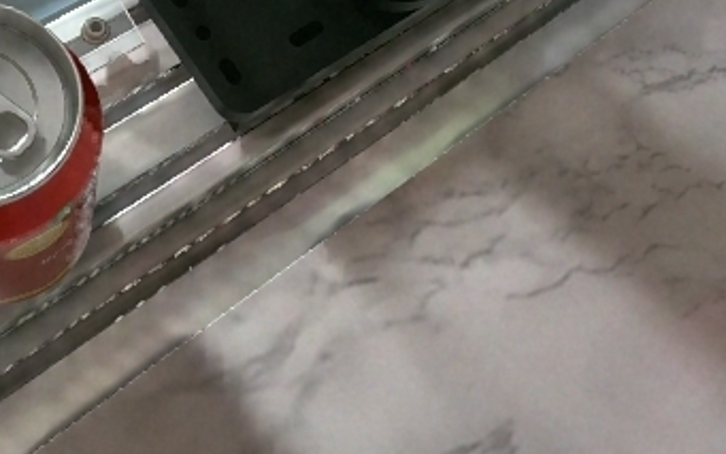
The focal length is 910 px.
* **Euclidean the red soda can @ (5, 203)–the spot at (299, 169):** 17.8 cm
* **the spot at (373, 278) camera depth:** 35.5 cm
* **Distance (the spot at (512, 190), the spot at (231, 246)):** 11.9 cm
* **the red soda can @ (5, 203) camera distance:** 20.9 cm
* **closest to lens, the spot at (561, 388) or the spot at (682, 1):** The spot at (561, 388)
